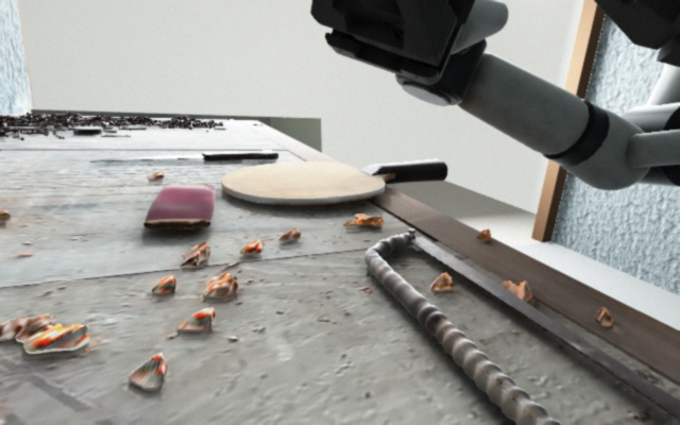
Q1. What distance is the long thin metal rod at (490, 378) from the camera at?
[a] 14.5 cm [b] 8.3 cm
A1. a

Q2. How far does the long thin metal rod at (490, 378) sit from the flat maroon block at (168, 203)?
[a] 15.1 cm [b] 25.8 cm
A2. b

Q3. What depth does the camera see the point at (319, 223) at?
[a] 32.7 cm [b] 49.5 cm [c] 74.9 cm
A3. a

